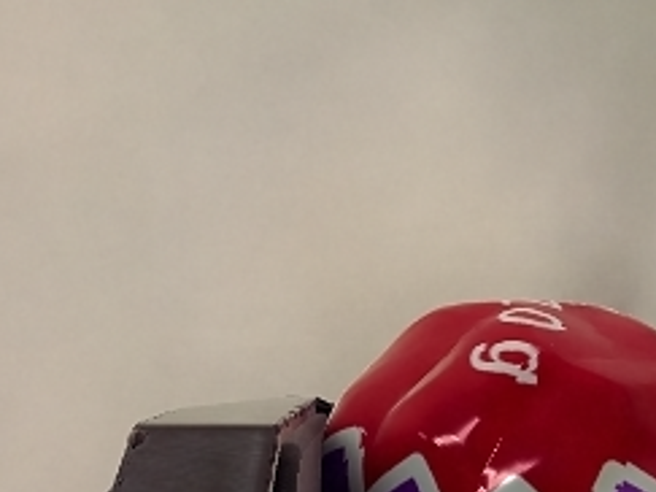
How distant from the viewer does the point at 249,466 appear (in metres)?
0.066

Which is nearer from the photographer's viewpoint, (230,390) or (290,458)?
(290,458)

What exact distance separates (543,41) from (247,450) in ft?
0.226

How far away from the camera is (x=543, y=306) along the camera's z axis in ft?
0.297

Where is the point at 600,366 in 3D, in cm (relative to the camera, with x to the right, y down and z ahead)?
(1.5, 0.7, 8.5)

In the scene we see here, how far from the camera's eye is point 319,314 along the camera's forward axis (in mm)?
131

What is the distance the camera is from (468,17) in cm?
12.8

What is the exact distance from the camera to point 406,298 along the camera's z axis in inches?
5.12

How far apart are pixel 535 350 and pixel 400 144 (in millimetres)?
46

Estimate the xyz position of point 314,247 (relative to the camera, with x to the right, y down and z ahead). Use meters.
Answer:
(-0.001, 0.000, 0.130)

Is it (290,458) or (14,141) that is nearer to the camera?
(290,458)

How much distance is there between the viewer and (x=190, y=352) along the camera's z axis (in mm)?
132

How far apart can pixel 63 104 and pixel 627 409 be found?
64 mm

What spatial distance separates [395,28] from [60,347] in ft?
0.126

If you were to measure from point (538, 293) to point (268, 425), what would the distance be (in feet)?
0.207

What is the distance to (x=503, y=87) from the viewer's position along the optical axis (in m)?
0.128

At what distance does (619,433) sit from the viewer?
0.268 ft

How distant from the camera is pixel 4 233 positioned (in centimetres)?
13.2

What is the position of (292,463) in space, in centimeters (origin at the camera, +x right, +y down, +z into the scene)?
(-0.2, 0.9, 6.8)
